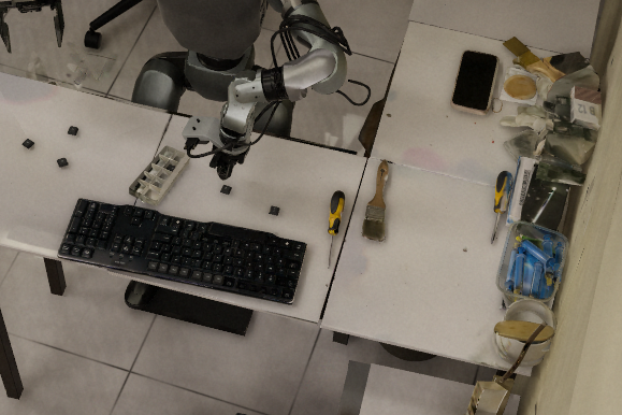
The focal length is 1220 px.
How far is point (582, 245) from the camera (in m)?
2.002
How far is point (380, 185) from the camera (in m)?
2.328
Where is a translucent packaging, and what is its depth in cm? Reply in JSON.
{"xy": [559, 123], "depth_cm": 231.9}
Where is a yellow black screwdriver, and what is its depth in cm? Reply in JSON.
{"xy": [333, 227], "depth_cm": 225.3}
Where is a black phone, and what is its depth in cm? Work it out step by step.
Location: (468, 95)
Endpoints: (455, 78), (493, 86)
Apparent size = √((493 - 455)² + (86 - 78)²) = 39 px
True size ≈ 8.0 cm
Distance from the camera = focal length × true size / apparent size = 1220 × 8.0 / 39 = 250.3 cm
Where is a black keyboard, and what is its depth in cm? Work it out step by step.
Location: (197, 245)
Endpoints: (67, 226), (300, 273)
Apparent size = √((300 - 67)² + (273 - 226)²) = 238 px
True size ≈ 43.5 cm
Distance from the camera = focal length × true size / apparent size = 1220 × 43.5 / 238 = 223.0 cm
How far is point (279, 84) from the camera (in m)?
2.058
